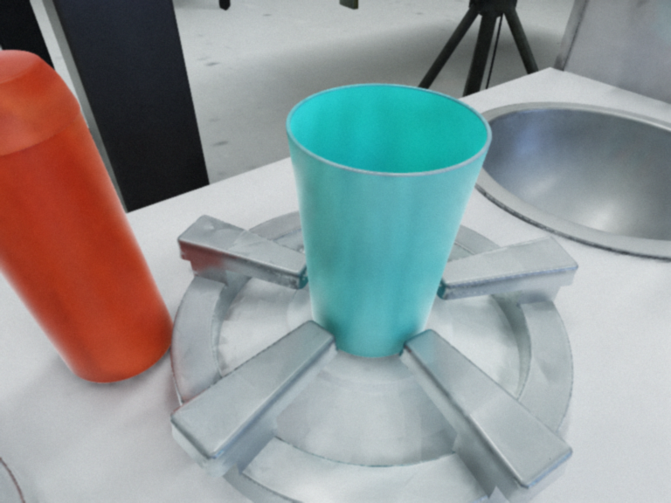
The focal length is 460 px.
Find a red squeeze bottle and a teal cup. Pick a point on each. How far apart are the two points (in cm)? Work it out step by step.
Red squeeze bottle: pixel (64, 189), depth: about 10.8 cm
Teal cup: pixel (363, 189), depth: about 9.7 cm
Difference across the image: about 6.9 cm
Depth difference = 10.8 - 9.7 = 1.1 cm
Total distance = sqrt(difference across the image^2 + depth difference^2) = sqrt(6.9^2 + 1.1^2) = 7.0 cm
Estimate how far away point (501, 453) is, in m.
0.106
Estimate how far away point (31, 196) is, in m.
0.103
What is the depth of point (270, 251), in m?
0.160
